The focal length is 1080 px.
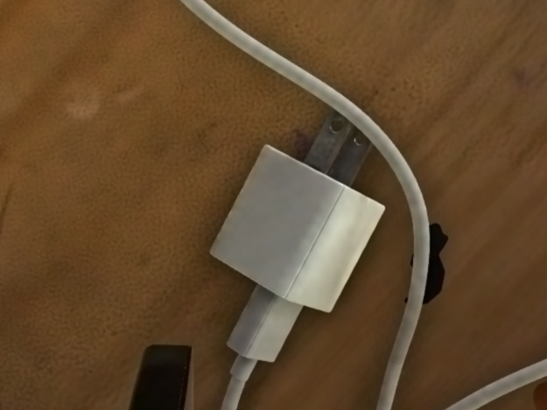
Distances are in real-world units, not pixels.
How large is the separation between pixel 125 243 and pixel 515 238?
98 millimetres

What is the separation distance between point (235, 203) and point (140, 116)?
0.126ft

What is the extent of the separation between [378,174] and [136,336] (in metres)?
0.073

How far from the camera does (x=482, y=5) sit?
269mm

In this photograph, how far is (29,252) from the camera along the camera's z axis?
0.269 m

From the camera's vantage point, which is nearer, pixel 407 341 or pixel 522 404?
pixel 407 341

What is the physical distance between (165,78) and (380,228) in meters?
0.065

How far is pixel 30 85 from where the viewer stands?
267mm

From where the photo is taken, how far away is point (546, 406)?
0.904 ft

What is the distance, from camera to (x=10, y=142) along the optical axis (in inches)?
10.54

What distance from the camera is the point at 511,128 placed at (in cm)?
27.1

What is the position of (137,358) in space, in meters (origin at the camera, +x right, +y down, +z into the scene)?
(-0.034, 0.039, 0.272)

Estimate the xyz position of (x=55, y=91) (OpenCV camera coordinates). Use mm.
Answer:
(-54, -28, 267)

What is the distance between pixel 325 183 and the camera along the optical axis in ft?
0.778

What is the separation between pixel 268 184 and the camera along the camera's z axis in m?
0.244
